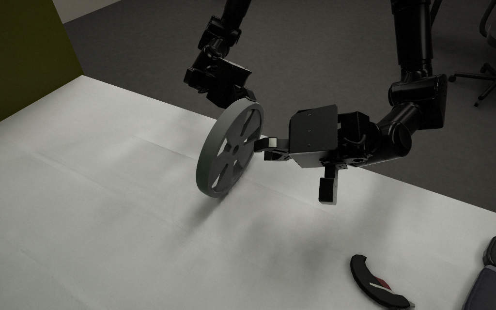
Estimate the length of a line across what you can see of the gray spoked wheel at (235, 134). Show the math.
Physical span ~ 26.7 cm
Edge pixels: (205, 194), (252, 101)
Span in pixels = sqrt((252 - 205)**2 + (194 - 101)**2) = 104 px
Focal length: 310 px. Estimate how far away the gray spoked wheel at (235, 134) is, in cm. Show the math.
Distance from the camera = focal length * physical span / span in pixels = 310 * 26.7 / 104 = 79.6 cm
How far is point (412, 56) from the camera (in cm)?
81.3
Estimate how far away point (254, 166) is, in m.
1.03
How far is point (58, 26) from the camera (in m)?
1.33
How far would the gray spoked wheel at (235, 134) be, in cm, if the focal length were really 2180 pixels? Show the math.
Distance from the camera = focal length * physical span / span in pixels = 2180 * 26.7 / 104 = 559.7 cm
